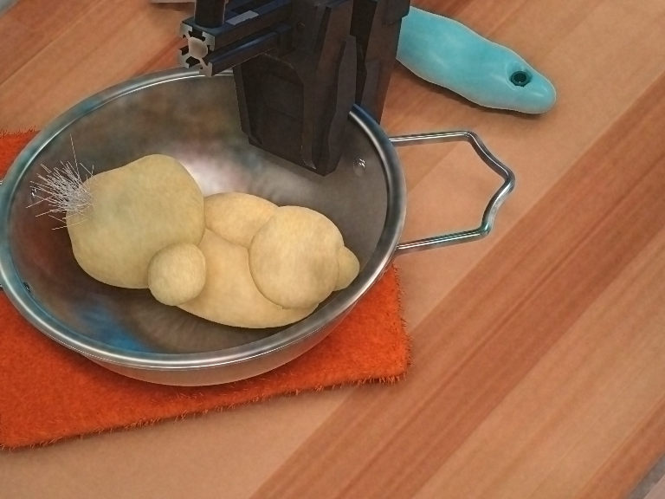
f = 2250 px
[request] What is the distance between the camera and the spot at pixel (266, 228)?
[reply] 52.4 centimetres
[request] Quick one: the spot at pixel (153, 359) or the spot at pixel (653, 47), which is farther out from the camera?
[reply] The spot at pixel (653, 47)
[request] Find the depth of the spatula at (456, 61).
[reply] 57.3 centimetres
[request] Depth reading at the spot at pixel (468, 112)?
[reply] 57.8 centimetres
